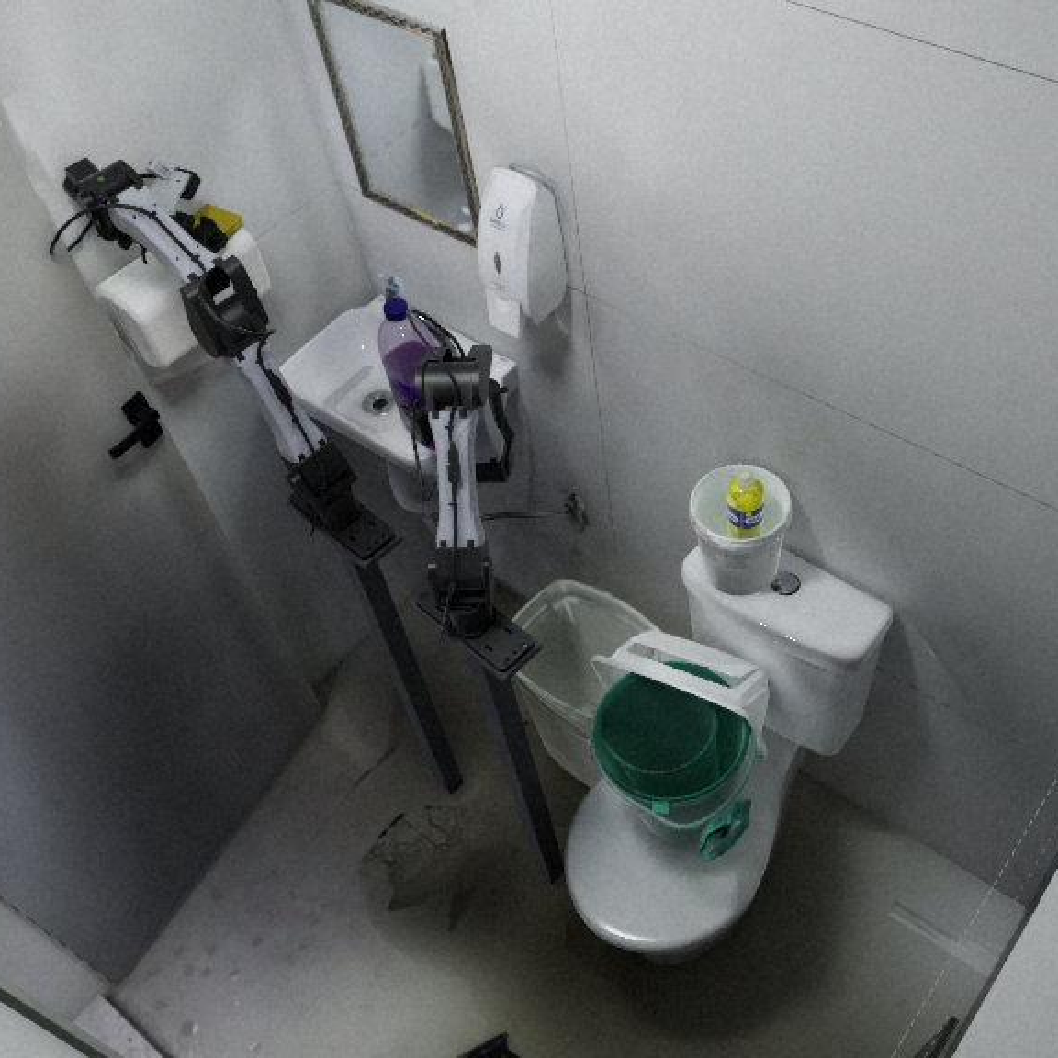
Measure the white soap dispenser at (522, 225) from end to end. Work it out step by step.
True span ≈ 21.5 cm
Endpoints: (522, 167), (522, 308)
Apparent span = 308 - 167 = 141 px
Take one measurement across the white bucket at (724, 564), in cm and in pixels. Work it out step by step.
True span ≈ 22.4 cm
Endpoints: (740, 465), (740, 596)
Apparent span = 596 - 465 = 131 px
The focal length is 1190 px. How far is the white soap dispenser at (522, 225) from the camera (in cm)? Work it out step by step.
Distance = focal length * true span / apparent span = 1190 * 21.5 / 141 = 181.5 cm
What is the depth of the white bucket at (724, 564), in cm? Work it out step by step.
Distance = focal length * true span / apparent span = 1190 * 22.4 / 131 = 203.5 cm
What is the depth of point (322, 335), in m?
2.340
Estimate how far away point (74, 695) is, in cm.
207.2
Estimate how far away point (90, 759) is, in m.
2.164
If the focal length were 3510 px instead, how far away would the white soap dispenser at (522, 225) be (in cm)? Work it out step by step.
Distance = focal length * true span / apparent span = 3510 * 21.5 / 141 = 535.2 cm
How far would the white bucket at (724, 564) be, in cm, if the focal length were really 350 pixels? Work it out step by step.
Distance = focal length * true span / apparent span = 350 * 22.4 / 131 = 59.8 cm
